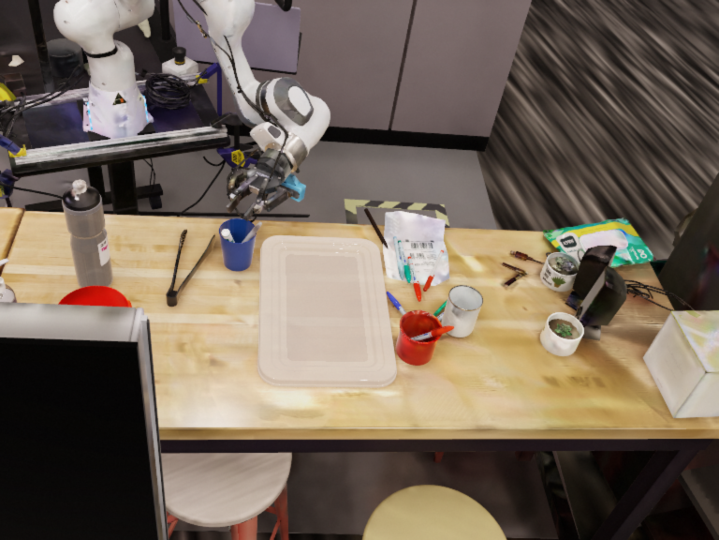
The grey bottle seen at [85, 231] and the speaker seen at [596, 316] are 3 feet apart.
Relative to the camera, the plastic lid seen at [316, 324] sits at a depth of 5 feet.
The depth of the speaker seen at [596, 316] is 5 feet.
